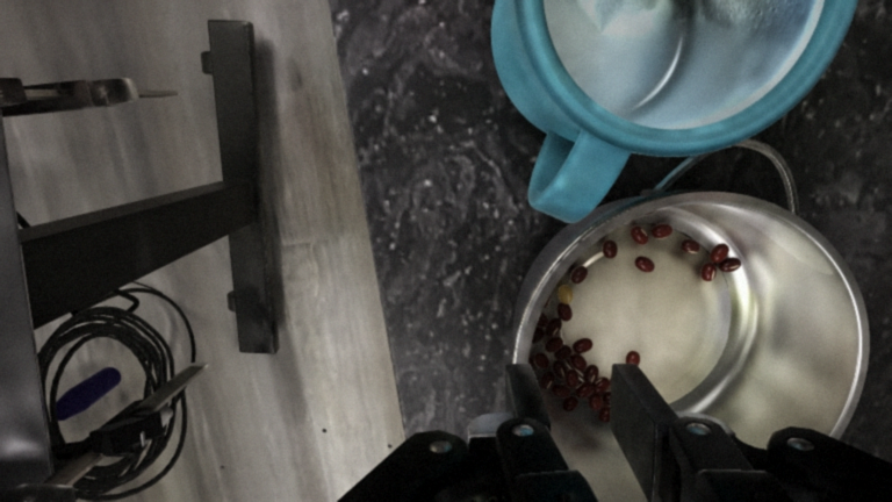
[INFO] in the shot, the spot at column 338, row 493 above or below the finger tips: below
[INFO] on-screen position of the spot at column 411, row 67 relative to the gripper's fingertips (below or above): above
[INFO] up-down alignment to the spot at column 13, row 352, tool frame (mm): down by 65
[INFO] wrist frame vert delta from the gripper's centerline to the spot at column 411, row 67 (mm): up by 104
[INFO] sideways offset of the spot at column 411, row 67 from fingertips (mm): left by 53
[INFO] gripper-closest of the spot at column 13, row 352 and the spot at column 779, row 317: spot at column 779, row 317
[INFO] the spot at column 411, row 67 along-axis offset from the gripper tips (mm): 70
